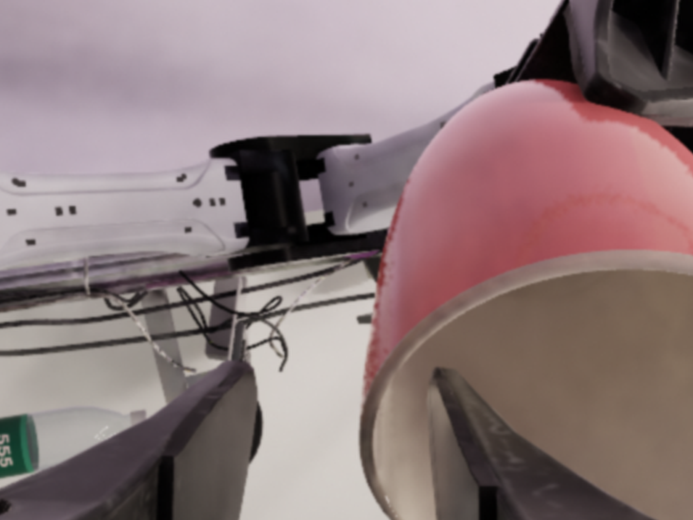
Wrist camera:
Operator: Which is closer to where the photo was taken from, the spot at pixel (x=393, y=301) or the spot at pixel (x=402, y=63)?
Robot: the spot at pixel (x=393, y=301)
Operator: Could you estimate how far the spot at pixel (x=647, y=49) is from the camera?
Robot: 20.3 cm
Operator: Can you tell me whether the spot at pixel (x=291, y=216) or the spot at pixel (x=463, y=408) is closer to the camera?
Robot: the spot at pixel (x=463, y=408)
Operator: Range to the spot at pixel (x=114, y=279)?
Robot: 75.4 cm
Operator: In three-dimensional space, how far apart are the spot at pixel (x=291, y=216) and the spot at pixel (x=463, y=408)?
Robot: 44.0 cm
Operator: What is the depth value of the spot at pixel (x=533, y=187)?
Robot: 13.1 cm
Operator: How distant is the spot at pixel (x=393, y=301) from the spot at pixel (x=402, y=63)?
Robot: 69.4 cm
